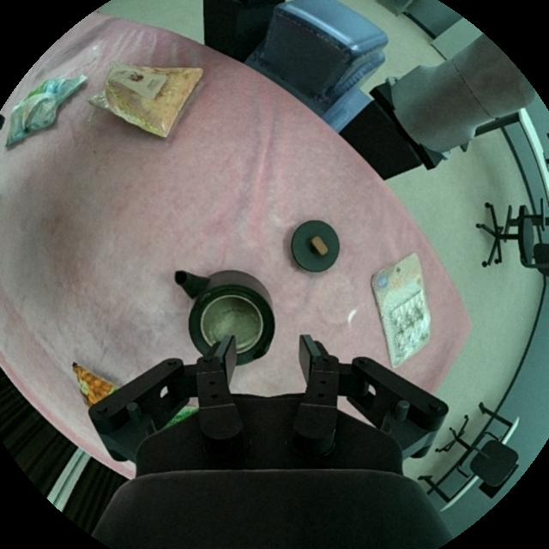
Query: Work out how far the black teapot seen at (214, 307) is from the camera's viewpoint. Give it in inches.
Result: 9.5
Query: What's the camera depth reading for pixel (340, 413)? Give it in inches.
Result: 2.6
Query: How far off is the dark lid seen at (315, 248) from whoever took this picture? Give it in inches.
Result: 9.4
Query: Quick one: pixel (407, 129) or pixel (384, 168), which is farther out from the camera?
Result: pixel (384, 168)
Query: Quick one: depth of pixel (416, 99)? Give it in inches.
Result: 8.3
